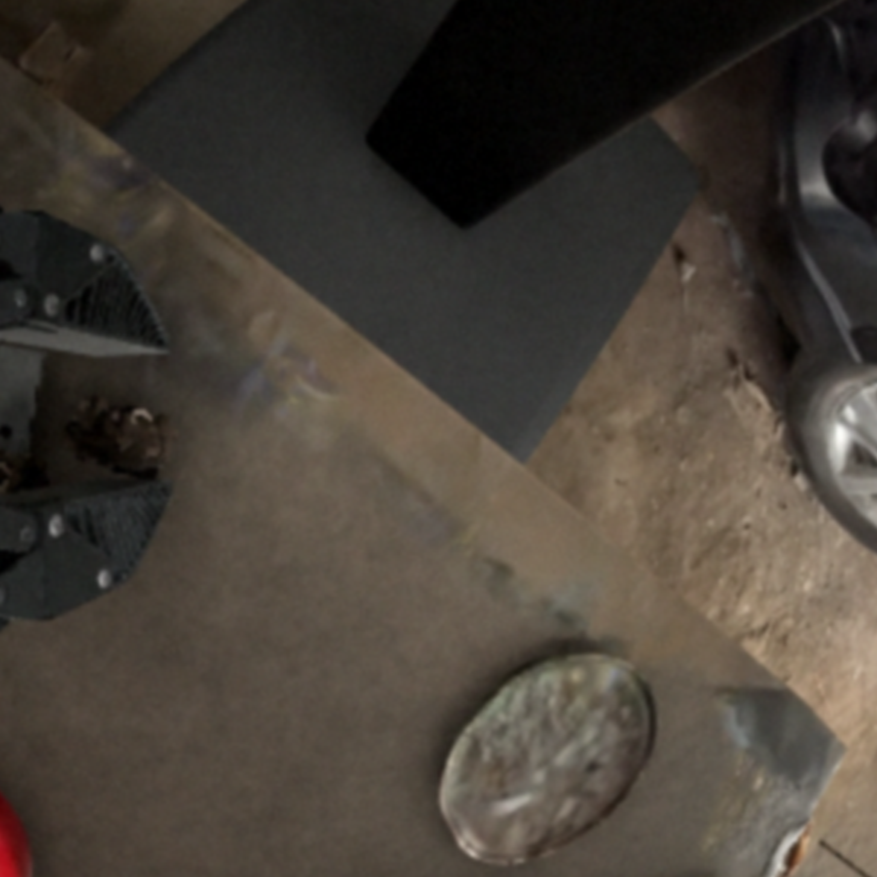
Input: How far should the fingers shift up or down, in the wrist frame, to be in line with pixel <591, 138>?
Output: 7.9 inches up
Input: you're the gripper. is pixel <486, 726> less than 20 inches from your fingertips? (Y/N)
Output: Y
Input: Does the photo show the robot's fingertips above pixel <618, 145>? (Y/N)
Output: N
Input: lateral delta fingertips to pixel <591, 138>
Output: 7.9 inches right
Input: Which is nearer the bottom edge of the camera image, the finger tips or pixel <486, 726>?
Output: pixel <486, 726>
